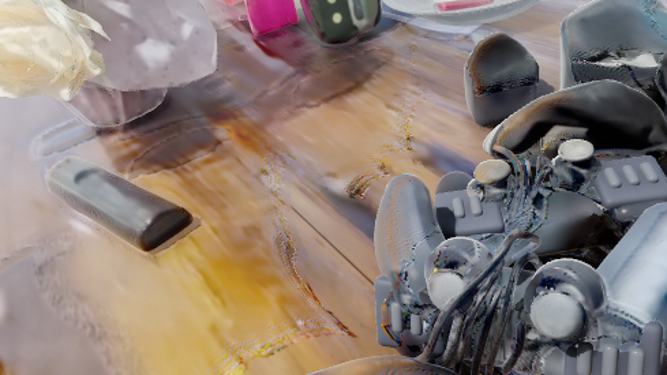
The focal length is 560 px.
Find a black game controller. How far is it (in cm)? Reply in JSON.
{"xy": [655, 312], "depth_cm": 22.0}
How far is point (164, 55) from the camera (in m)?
0.534
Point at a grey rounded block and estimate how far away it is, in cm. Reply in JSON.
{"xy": [131, 213], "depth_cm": 43.2}
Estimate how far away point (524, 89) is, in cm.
43.3
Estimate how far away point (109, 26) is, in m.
0.498
